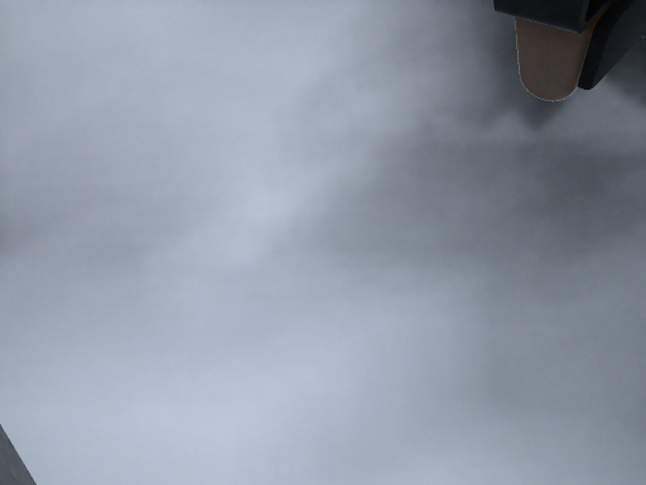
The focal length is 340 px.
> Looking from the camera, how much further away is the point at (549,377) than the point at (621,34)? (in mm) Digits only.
32
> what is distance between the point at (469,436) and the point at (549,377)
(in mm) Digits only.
32
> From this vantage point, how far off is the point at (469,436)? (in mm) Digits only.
110
